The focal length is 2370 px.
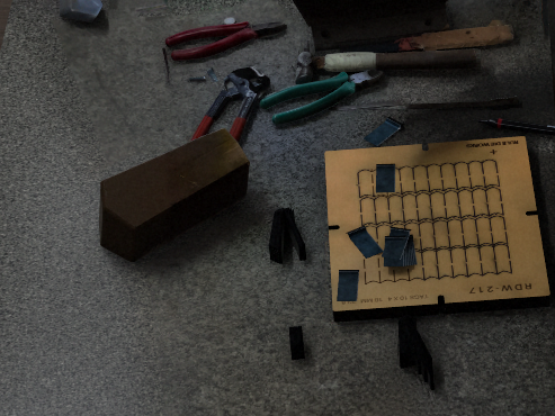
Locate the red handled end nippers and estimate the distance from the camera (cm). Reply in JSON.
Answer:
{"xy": [248, 86], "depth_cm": 307.3}

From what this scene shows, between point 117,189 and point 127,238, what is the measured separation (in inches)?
2.42

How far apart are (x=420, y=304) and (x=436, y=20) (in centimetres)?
54.4

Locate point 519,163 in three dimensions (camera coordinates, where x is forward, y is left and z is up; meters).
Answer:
(2.908, -0.298, 0.055)

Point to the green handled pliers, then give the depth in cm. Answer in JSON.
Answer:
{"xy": [350, 82], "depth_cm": 307.0}

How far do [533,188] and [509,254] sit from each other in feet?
0.398

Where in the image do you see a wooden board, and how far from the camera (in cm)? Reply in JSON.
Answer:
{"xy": [462, 187], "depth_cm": 288.4}

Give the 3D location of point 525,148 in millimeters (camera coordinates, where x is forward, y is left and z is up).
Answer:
(2928, -307, 73)

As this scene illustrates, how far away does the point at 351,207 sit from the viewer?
2.873 metres

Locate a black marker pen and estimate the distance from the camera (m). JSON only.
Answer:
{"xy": [528, 127], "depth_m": 2.972}

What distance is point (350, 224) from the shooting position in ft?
9.351

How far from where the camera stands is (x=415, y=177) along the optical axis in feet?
9.531

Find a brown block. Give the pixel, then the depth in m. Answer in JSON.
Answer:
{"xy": [150, 192], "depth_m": 2.832}

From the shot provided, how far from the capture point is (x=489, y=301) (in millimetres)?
2736

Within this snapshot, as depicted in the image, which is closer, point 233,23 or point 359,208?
point 359,208

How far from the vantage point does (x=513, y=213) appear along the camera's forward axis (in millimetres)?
2842

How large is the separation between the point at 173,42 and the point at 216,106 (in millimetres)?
150

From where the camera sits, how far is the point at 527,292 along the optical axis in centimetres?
273.7

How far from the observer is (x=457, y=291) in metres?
2.748

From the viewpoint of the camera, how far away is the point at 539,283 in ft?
9.012

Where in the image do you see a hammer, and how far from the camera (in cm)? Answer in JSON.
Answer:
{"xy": [422, 60], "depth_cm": 306.7}
